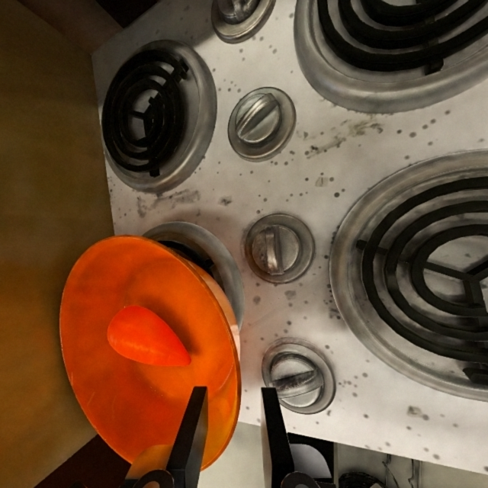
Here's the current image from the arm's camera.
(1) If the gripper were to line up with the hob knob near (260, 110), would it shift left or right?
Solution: right
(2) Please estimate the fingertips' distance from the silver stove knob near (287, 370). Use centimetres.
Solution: 6 centimetres
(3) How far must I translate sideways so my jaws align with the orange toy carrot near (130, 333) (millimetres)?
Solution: 78 millimetres left
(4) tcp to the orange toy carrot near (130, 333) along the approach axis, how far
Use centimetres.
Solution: 5 centimetres
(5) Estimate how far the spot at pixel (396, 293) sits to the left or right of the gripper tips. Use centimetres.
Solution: 9 centimetres right
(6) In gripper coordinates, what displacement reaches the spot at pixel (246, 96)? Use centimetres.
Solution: 1 centimetre right; 19 centimetres up; 6 centimetres forward
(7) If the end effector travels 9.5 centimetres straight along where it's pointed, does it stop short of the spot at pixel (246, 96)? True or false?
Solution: false
